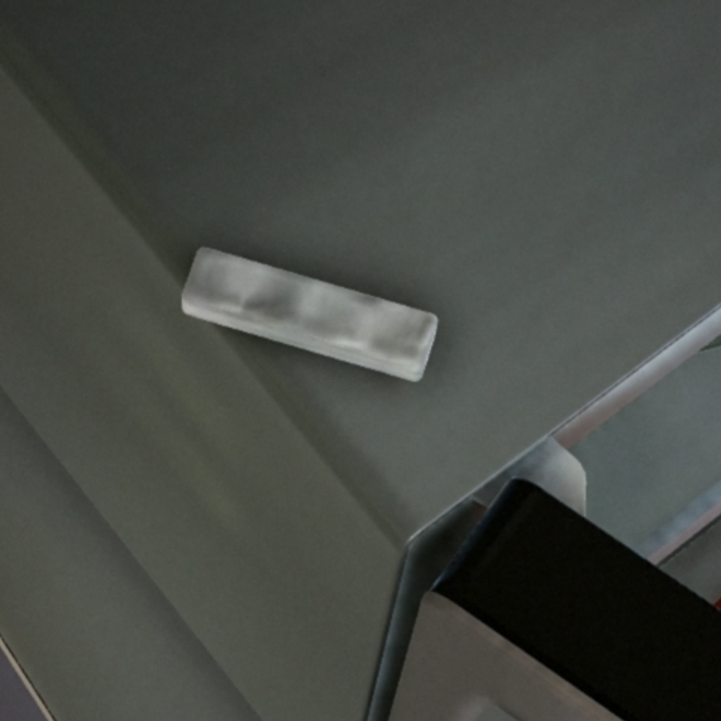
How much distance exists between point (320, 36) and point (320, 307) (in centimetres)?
6.3

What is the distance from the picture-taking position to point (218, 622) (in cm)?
66.4

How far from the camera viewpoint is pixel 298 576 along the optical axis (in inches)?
21.04

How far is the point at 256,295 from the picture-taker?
0.446 metres

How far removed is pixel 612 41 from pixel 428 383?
3.30 inches

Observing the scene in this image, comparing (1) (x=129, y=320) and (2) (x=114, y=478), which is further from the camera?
(2) (x=114, y=478)

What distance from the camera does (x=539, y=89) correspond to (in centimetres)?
47.4

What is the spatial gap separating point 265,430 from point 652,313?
0.265 feet

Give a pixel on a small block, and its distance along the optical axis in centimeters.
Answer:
(350,331), 44.4 centimeters

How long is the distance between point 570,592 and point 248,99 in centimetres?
11.7

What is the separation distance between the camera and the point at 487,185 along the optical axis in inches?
18.35

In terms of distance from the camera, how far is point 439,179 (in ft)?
1.529

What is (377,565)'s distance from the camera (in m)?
0.465

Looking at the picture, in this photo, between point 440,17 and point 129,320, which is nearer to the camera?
point 440,17

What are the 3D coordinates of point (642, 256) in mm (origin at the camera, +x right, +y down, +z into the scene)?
(55, -20, 462)

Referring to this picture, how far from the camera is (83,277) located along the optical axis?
0.534m

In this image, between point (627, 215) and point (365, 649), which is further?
point (365, 649)

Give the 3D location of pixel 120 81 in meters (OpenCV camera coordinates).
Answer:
(-0.047, -0.055, 0.470)
